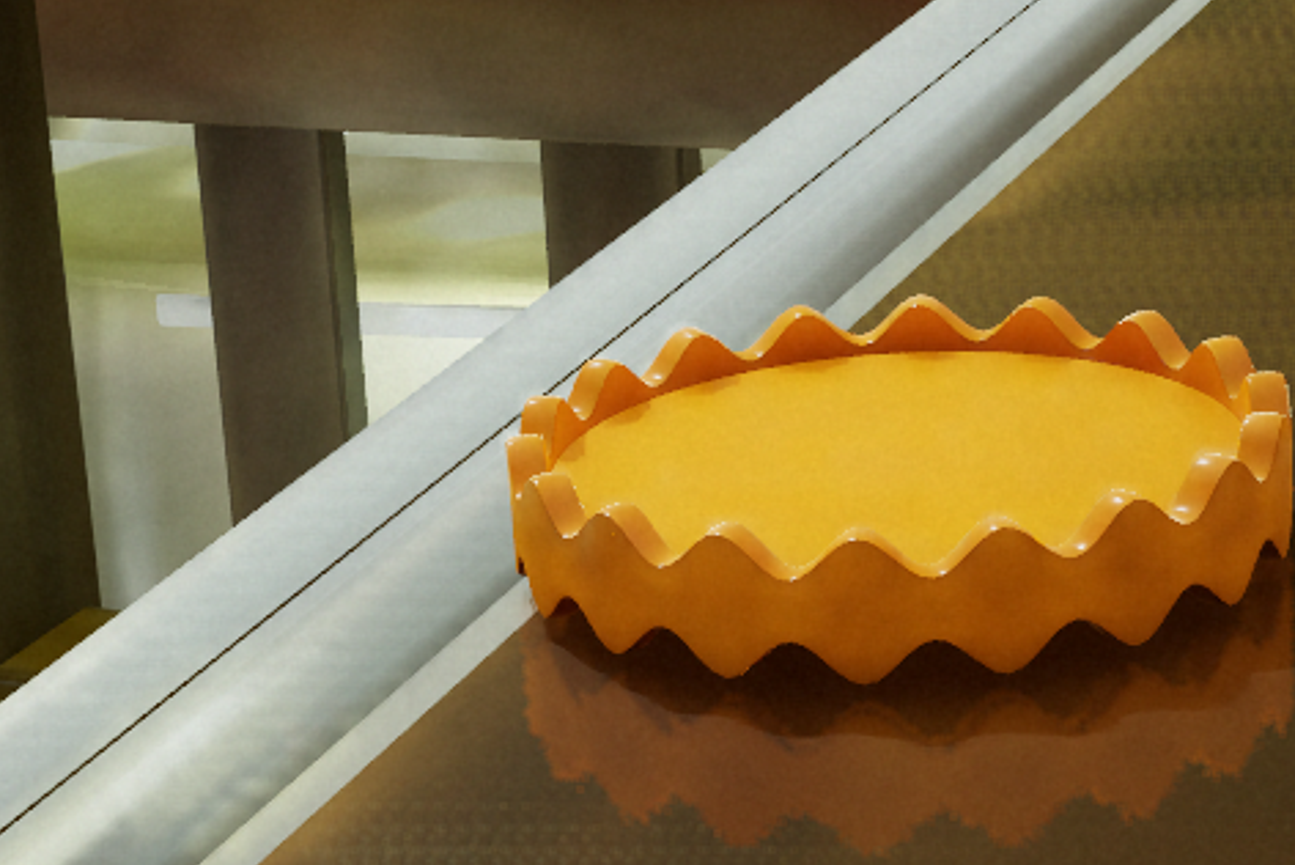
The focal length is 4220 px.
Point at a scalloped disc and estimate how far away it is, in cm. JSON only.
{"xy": [777, 517], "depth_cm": 17.1}
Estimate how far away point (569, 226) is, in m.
1.058
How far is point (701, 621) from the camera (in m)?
0.165
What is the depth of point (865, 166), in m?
0.243
